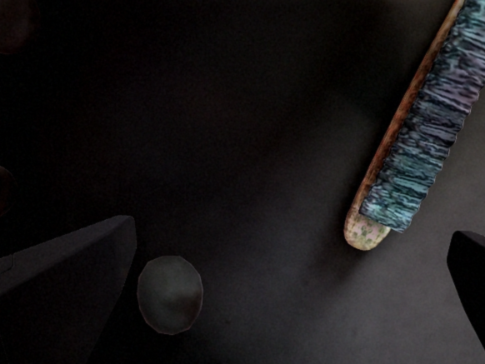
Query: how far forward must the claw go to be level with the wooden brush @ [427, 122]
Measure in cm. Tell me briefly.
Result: The wooden brush @ [427, 122] is 8.0 centimeters ahead.
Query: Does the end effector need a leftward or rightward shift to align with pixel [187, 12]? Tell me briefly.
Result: Hmm, left.
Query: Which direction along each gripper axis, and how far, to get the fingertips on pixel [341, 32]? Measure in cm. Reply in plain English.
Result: To get to pixel [341, 32]: 2.8 centimeters to the right, 5.3 centimeters up and 12.1 centimeters forward.
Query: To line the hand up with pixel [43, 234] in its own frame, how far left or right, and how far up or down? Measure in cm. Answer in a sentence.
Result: It's 14.3 centimeters to the left and 6.0 centimeters down in the gripper's frame.
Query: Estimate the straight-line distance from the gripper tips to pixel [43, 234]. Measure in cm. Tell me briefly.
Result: approx 19.0 centimeters
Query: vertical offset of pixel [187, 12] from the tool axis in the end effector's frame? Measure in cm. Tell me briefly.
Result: The gripper should go 6.2 centimeters up.
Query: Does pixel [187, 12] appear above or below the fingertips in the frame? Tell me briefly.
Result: In the frame, pixel [187, 12] is above the fingertips.
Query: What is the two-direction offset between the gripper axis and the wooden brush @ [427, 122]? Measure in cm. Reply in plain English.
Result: 6.3 centimeters to the right and 1.7 centimeters up to line up with the wooden brush @ [427, 122].
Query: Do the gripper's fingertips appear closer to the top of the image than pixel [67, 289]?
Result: Yes.
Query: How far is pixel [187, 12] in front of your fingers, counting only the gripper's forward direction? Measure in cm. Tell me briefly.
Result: Approx. 12.8 centimeters.
